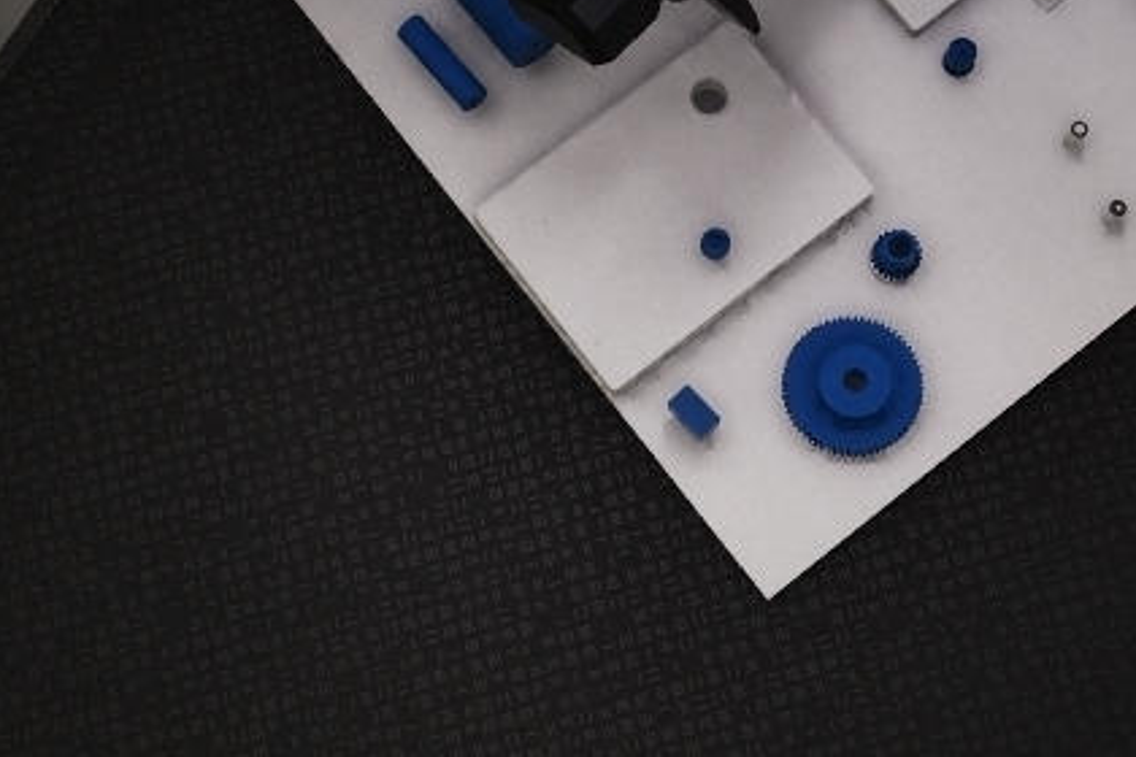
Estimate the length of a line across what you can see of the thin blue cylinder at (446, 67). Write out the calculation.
Physical size ≈ 5.2 cm
Edges: (405, 21), (478, 104)
Size in the image = √((478 - 405)² + (104 - 21)²) = 111 px
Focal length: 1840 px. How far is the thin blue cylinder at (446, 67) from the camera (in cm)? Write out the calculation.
Distance = focal length · physical size / size in the image = 1840 · 5.2 / 111 = 86.2 cm
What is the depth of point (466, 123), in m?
0.857
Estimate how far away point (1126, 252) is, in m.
0.835
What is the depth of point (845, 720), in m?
0.794
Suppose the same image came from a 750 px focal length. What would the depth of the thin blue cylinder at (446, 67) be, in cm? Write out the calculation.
Distance = focal length · physical size / size in the image = 750 · 5.2 / 111 = 35.1 cm
